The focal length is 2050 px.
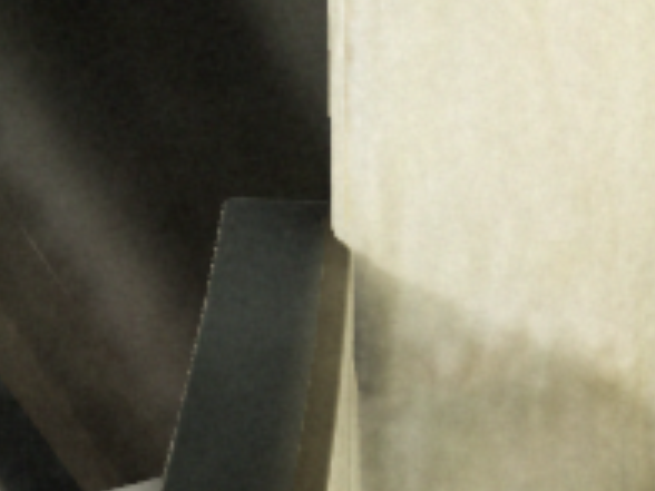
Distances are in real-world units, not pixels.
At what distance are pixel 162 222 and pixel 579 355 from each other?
86 millimetres

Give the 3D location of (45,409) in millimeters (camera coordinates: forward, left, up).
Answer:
(191, 26, -15)

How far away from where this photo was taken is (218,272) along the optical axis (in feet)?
0.33

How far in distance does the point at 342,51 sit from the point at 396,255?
0.01 meters

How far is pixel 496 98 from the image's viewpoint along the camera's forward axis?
9.9cm

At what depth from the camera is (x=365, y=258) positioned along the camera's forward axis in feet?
0.34

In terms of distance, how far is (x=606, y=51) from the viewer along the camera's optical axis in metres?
0.10

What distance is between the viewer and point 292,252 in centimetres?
10.3

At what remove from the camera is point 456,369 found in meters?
0.11

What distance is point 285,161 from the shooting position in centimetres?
19.3

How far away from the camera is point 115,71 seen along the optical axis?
0.18m

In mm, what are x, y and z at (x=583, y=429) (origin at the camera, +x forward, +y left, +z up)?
(107, -13, -10)

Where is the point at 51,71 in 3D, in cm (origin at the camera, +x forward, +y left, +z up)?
(17.8, 2.4, 1.5)

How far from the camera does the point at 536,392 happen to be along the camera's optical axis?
0.11m

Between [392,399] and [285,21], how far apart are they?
90 millimetres
